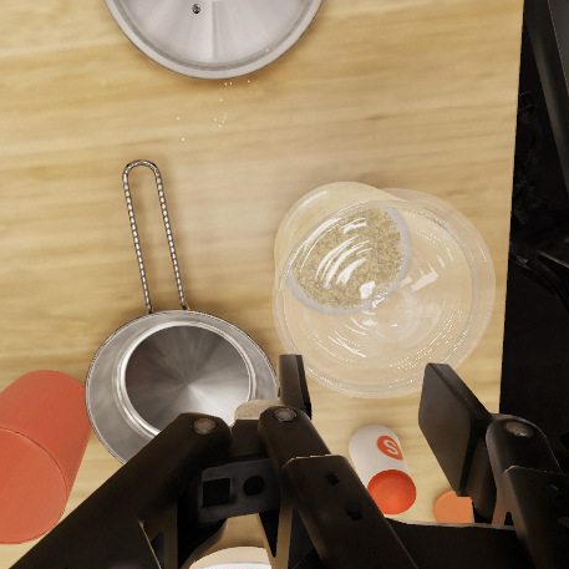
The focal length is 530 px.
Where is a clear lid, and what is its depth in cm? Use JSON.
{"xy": [397, 259], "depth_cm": 21.5}
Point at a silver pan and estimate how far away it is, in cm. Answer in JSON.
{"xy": [212, 376], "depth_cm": 34.7}
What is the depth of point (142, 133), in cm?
30.1
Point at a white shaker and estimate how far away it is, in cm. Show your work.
Position in the image: (375, 461)
Opposite edges: (366, 426), (398, 513)
Span in pixels = √((398 − 366)² + (513 − 426)²) = 93 px
True span ≈ 5.8 cm
Depth = focal length × true span ÷ span in pixels = 530 × 5.8 ÷ 93 = 33.1 cm
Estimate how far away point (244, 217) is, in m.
0.32
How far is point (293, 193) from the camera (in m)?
0.31
